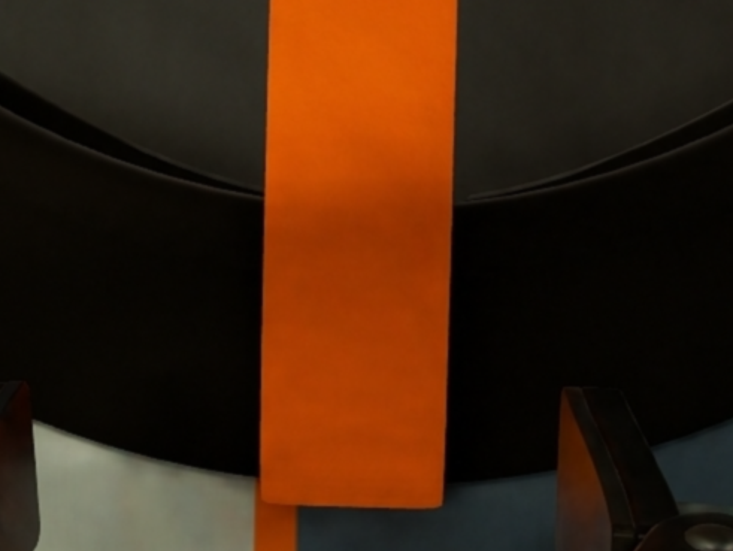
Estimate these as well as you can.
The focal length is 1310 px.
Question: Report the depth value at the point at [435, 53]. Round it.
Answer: 7 in

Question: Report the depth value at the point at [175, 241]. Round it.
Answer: 7 in

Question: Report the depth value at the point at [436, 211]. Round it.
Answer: 7 in

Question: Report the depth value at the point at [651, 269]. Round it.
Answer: 7 in

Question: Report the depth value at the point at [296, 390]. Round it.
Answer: 7 in

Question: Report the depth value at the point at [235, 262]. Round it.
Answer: 7 in

